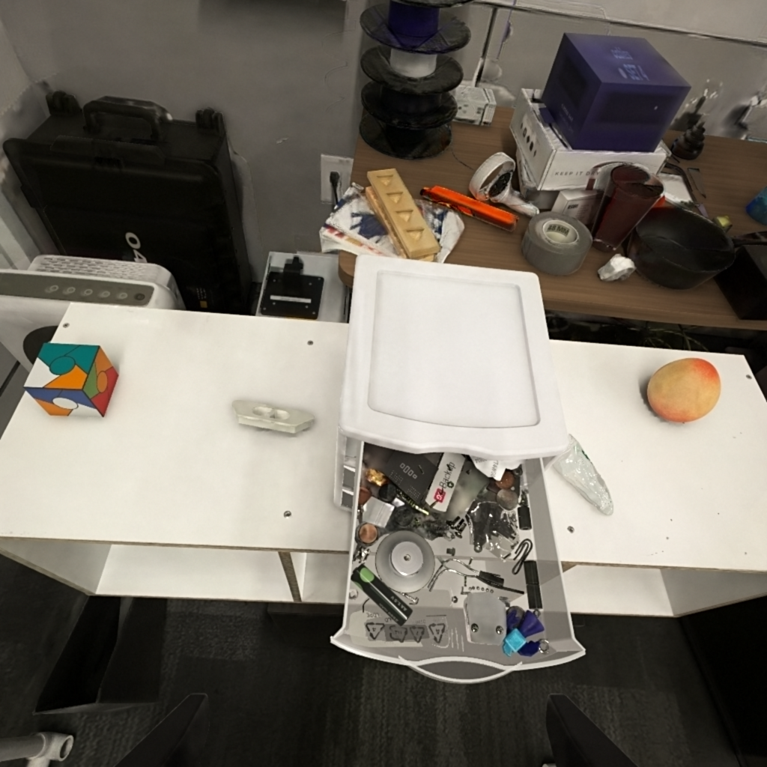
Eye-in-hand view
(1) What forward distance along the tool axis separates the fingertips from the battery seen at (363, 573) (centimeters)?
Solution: 21.0 centimeters.
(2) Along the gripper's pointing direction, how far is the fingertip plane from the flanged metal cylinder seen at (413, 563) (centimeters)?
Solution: 21.5 centimeters.
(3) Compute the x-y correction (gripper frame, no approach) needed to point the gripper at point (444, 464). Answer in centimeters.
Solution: Right: 5.2 centimeters, down: 3.6 centimeters.
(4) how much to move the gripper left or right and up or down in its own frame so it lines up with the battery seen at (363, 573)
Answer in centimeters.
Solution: Left: 1.3 centimeters, down: 9.6 centimeters.
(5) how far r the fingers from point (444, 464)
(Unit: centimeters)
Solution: 28.0 centimeters.
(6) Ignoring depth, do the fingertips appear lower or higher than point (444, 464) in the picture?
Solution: Lower.
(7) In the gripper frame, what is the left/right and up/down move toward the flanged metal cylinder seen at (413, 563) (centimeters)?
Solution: Right: 2.4 centimeters, down: 9.2 centimeters.
